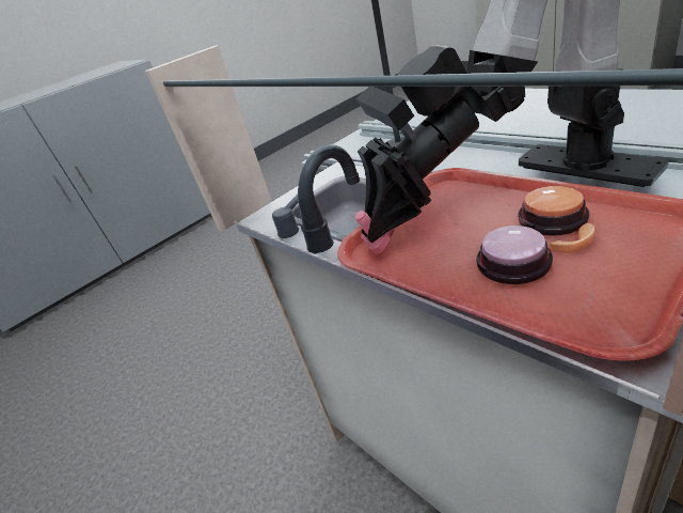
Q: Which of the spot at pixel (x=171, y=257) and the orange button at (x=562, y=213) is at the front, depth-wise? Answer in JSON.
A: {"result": "orange button at (x=562, y=213)"}
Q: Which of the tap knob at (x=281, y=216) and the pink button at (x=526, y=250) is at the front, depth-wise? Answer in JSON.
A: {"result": "pink button"}
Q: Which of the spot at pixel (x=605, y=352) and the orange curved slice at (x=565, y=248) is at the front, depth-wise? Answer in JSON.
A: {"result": "spot at pixel (x=605, y=352)"}
